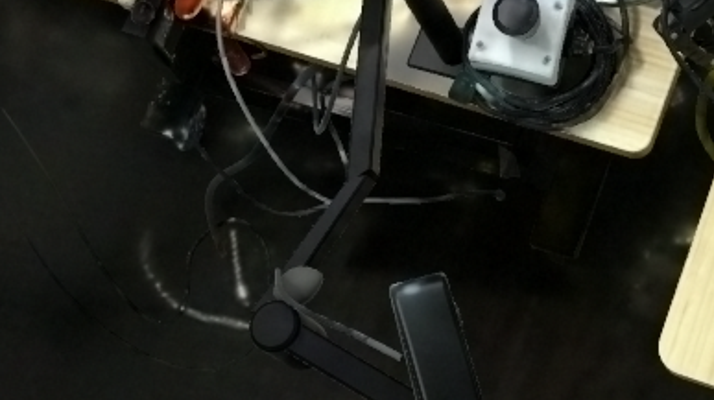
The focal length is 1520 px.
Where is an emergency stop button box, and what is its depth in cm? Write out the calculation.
Location: (537, 43)
Opposite edges: (476, 22), (592, 47)
Apparent size = √((592 − 476)² + (47 − 22)²) = 119 px
Physical size ≈ 10.2 cm
Depth = focal length × physical size / apparent size = 1520 × 10.2 / 119 = 130.3 cm
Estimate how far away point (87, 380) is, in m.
2.229
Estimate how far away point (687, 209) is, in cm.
217.3
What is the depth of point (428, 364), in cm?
83.9
